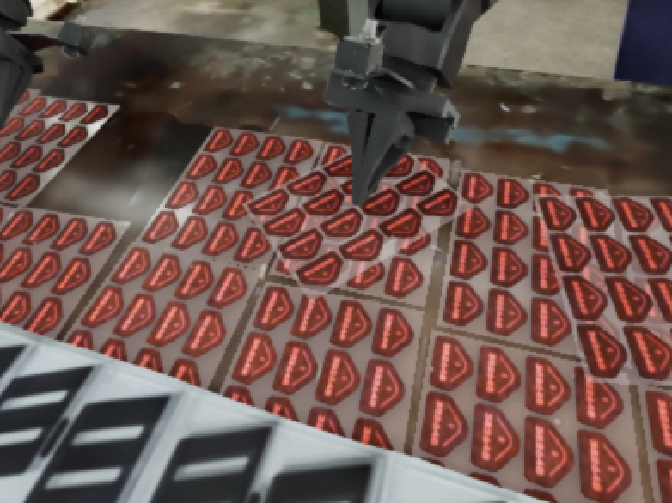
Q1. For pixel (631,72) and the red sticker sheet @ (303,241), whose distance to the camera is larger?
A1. Pixel (631,72).

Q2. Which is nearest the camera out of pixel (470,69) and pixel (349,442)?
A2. Pixel (349,442).

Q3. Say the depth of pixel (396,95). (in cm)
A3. 40.2 cm.

